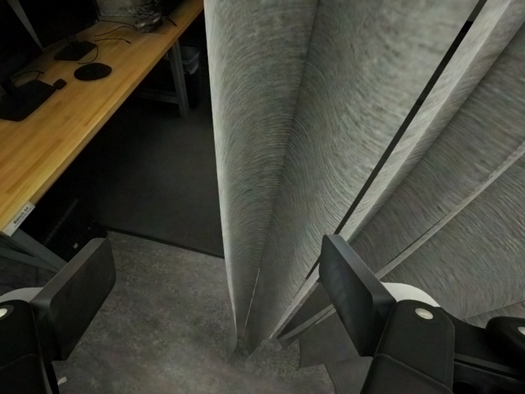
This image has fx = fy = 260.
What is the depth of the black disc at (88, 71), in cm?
178.5
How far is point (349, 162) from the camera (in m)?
0.17
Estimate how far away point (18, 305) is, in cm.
6.3
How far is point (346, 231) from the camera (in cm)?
20.9
